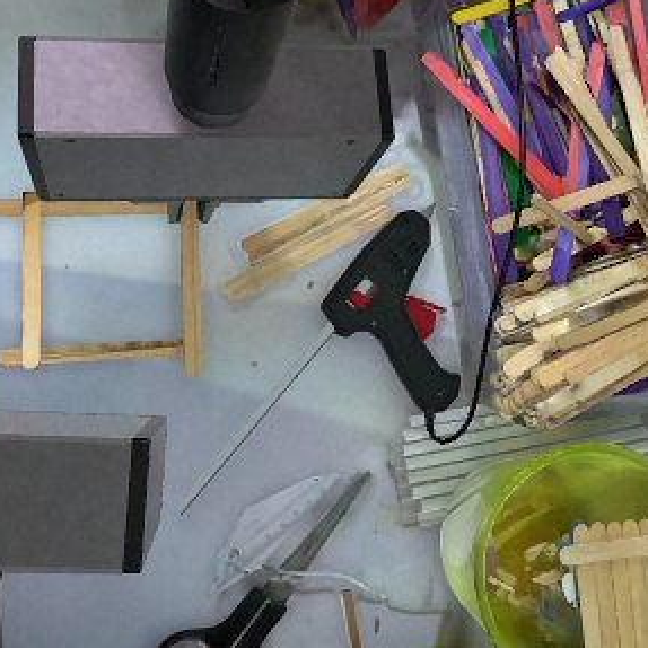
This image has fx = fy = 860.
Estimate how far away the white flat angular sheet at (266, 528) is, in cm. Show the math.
True span: about 3.0 cm
Edges: (245, 510), (281, 541)
Apparent span = sqrt((281 - 245)^2 + (541 - 510)^2) = 48 px
Distance = focal length * true span / apparent span = 860 * 3.0 / 48 = 53.8 cm
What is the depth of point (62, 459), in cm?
28.4
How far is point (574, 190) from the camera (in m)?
0.529
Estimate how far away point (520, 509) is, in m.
0.572
